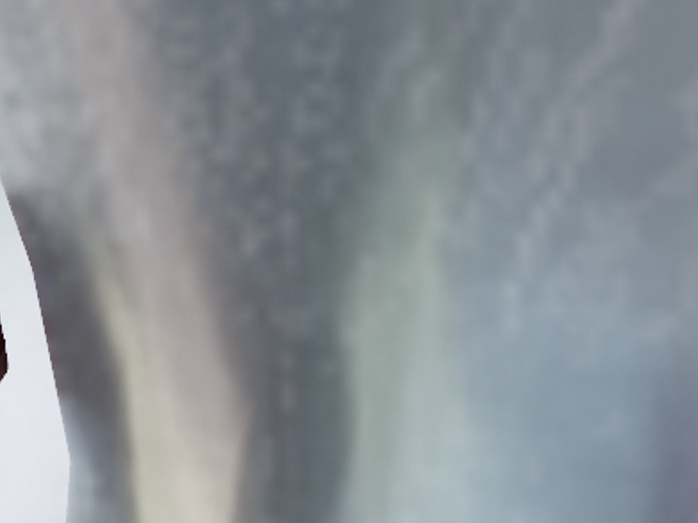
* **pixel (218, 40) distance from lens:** 3.6 centimeters
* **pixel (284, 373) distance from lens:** 3.9 centimeters
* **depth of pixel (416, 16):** 3.5 centimeters
